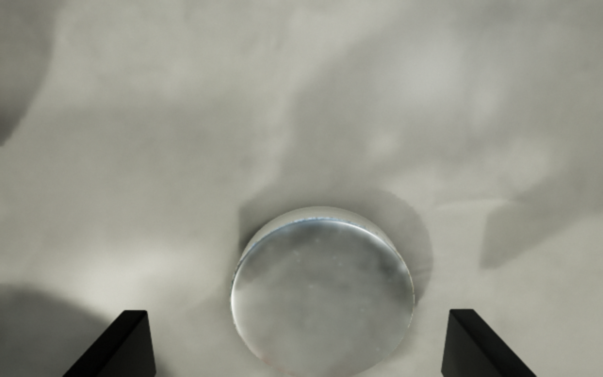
Query: Where along the depth axis is the spot at (157, 54), counting from the camera? I need it in centimetres. Format: JSON
Result: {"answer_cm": 9.0}
Query: Give me the range from the camera to the spot at (497, 337). I need it in centimetres. Format: JSON
Result: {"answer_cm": 6.6}
Query: what is distance of the silver lid at (313, 288) to the camera
I need it in centimetres. Format: JSON
Result: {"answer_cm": 9.3}
Query: What depth would a depth sensor at the camera report for the spot at (248, 268)? I need it in centimetres. Format: JSON
Result: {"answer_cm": 9.2}
Query: Looking at this photo, what's the depth of the spot at (506, 111)? I need it in centimetres. Format: JSON
Result: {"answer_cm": 9.1}
Query: Tell me the distance between the camera and the spot at (317, 223). I need it in centimetres. Format: JSON
Result: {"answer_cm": 8.8}
